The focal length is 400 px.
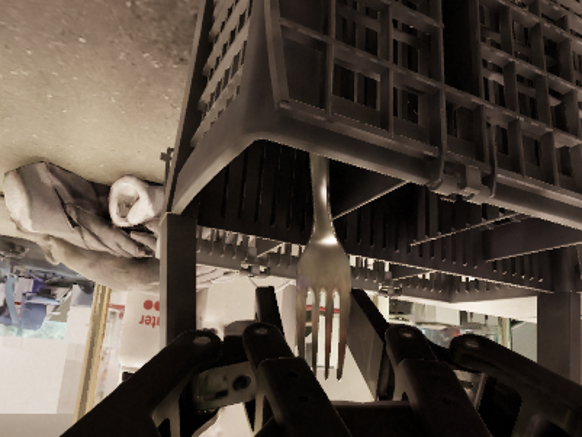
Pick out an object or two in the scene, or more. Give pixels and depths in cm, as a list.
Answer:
- grey cutlery basket (411, 105): 12.5 cm
- crumpled grey cloth (87, 212): 40.5 cm
- metal fork (321, 250): 16.7 cm

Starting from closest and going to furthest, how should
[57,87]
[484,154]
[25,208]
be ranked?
[484,154]
[57,87]
[25,208]

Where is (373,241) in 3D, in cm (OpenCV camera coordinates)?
(3.6, 1.2, 18.5)

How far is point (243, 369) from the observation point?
0.112 meters

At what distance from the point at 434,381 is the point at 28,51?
28.1 cm

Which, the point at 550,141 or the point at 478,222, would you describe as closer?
the point at 550,141

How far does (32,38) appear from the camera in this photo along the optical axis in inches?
9.12

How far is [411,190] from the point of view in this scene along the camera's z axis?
0.662 feet

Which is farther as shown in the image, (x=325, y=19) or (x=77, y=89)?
(x=77, y=89)

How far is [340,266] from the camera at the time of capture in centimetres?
16.5

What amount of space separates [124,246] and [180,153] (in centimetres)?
31.2

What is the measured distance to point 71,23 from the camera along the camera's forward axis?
22.1cm

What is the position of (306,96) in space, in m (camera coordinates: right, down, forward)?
(0.003, -0.027, 0.095)

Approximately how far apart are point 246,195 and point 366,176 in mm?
48

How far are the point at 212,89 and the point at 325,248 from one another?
0.075m

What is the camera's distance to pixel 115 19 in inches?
8.60

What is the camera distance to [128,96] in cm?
28.1

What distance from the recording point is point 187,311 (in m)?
0.132
